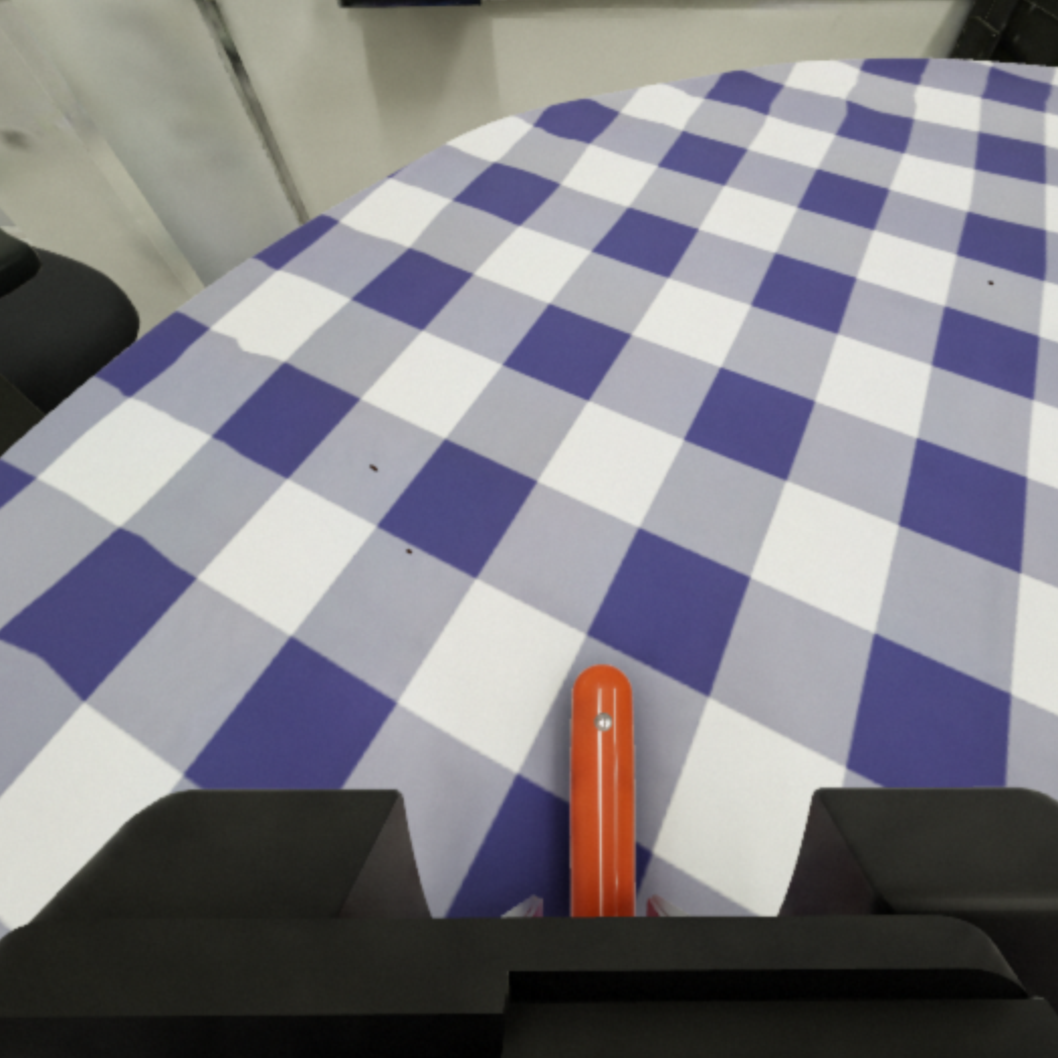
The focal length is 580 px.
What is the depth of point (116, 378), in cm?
24.1
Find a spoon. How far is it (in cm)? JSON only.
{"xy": [600, 788], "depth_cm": 14.9}
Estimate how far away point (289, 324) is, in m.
0.26
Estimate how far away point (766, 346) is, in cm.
25.7
